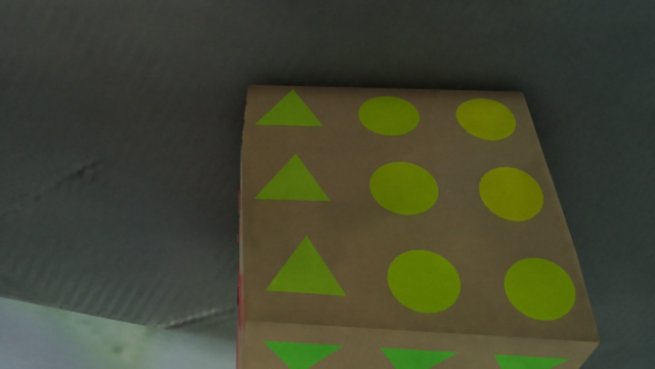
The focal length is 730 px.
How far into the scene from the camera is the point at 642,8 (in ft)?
0.444

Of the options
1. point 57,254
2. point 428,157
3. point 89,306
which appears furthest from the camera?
point 89,306

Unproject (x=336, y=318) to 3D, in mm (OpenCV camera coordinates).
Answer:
(1, 21, 113)

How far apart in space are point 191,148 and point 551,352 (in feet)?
0.289

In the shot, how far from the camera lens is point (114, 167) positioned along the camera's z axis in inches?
6.65

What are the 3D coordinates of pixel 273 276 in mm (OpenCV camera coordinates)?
(-9, 15, 117)

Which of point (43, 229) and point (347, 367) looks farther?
point (43, 229)

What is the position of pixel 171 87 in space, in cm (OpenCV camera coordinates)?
(-3.2, -2.0, 15.0)

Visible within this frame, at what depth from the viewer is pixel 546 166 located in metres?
0.138

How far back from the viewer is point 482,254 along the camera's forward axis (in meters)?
0.123

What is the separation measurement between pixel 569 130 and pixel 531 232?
42 mm

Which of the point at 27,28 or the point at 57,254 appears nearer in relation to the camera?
the point at 27,28

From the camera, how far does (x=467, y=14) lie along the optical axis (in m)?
0.136

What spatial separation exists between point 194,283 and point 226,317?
0.78 inches

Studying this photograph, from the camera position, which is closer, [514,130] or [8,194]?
[514,130]

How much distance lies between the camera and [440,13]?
0.447ft

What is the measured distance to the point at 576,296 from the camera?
12.1 cm

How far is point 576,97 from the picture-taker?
152 mm

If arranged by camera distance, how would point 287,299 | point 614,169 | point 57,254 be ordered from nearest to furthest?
point 287,299
point 614,169
point 57,254

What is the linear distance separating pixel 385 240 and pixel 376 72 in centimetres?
4.0

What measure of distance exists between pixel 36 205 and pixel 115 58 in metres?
0.055

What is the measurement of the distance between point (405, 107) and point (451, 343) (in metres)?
0.050

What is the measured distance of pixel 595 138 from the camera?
16.2 centimetres
